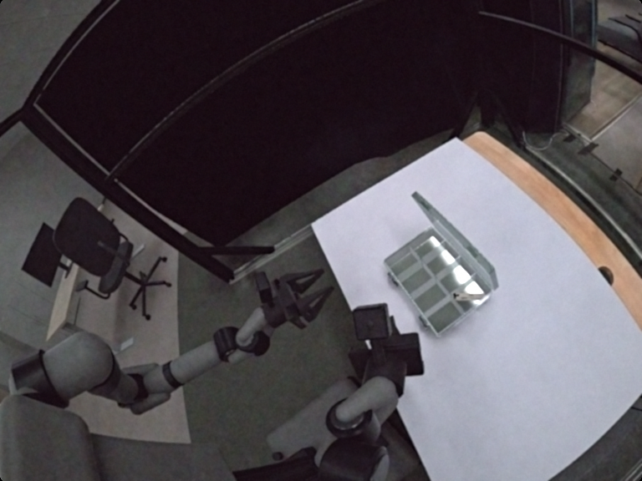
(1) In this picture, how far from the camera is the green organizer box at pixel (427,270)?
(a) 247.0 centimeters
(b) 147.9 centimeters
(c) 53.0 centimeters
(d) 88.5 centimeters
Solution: c
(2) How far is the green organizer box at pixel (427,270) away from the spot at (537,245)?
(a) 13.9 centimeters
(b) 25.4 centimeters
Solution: b
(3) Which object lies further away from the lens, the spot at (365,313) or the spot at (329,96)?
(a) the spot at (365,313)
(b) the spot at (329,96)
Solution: b
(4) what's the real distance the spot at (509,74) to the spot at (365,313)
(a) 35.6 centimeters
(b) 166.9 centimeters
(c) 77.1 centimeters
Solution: b
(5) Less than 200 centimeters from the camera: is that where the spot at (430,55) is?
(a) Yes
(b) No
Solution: a
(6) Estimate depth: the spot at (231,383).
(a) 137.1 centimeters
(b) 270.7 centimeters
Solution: a
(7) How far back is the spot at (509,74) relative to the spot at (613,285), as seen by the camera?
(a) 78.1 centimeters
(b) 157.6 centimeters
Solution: a
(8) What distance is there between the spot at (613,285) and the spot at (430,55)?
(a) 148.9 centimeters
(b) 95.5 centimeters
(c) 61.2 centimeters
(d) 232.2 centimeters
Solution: a
